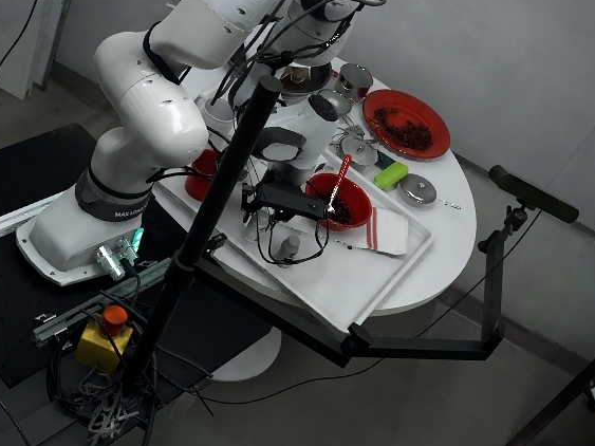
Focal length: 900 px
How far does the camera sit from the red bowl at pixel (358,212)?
The red bowl at pixel (358,212) is at a depth of 6.8 feet.
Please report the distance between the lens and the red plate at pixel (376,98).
Along the camera's viewing axis, the red plate at pixel (376,98) is 8.0 feet out.
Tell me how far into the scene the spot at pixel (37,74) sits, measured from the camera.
From the lens, the spot at pixel (37,74) is about 9.9 feet away.
